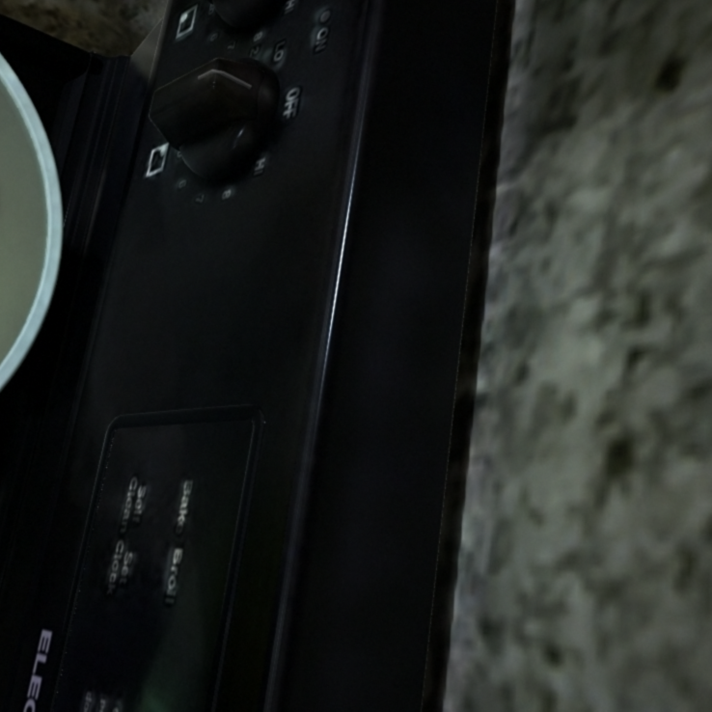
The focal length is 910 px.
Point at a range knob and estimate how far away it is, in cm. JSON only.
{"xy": [223, 106], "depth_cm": 34.2}
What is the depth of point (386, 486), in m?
0.291
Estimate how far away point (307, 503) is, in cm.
27.4
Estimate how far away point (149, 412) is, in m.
0.346
